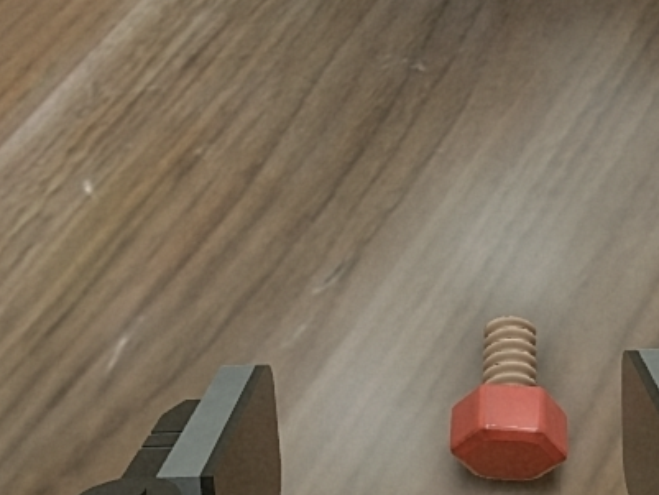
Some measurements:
**How far back from the lens is the red screw @ 513,416? I need it in inches. A rough figure will do. Tell me briefly.**
Depth: 8 inches.

**what is distance of pixel 43,244 to the camera
I need it in inches. A rough figure will do. Tell me briefly.**
11 inches.

**If I'm looking through this camera, how far away is pixel 336,212? I need it in inches. A rough figure will do. Tell me briefly.**
I'd say 10 inches.

**Identify whichever of pixel 331,206 and pixel 485,402 lies farther from the camera. Tell me briefly.**
Pixel 331,206 is further away.

